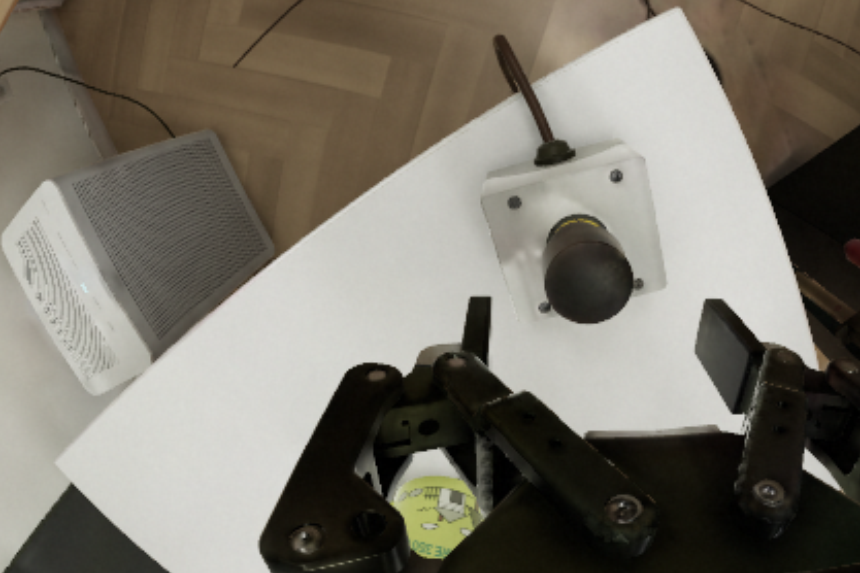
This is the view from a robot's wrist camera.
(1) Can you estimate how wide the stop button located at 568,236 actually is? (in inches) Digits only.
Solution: 3.1
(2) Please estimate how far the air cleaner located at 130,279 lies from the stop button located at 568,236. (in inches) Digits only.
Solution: 29.2
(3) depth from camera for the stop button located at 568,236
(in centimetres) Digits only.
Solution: 19.7
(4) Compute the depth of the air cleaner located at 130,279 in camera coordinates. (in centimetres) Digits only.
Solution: 63.2
